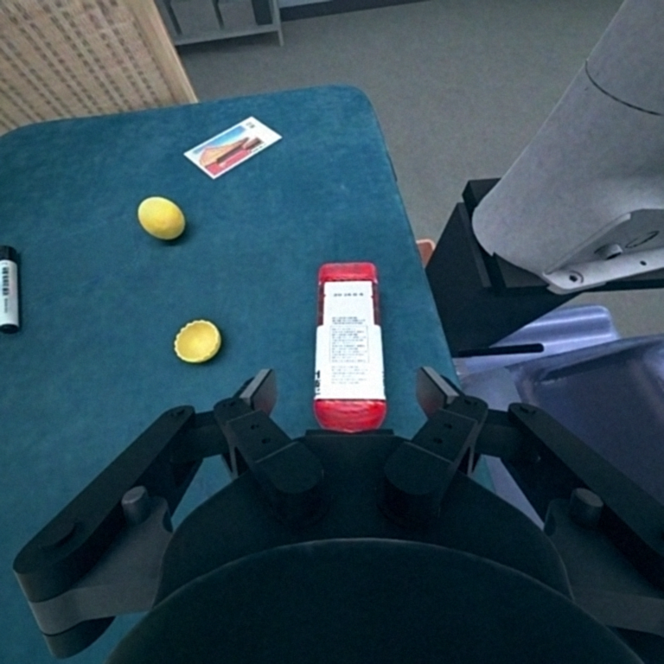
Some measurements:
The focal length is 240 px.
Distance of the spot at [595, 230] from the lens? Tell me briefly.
I'd say 211 mm.

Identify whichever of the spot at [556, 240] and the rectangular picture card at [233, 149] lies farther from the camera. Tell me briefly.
The rectangular picture card at [233, 149].

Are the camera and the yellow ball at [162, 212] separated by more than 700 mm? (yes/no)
no

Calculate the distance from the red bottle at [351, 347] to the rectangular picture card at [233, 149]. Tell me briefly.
426 mm or so.

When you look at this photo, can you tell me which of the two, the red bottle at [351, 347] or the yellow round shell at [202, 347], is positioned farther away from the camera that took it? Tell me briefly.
Farther: the yellow round shell

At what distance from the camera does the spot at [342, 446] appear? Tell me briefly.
Looks like 77 mm.

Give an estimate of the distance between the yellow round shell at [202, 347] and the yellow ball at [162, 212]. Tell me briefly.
I get 184 mm.

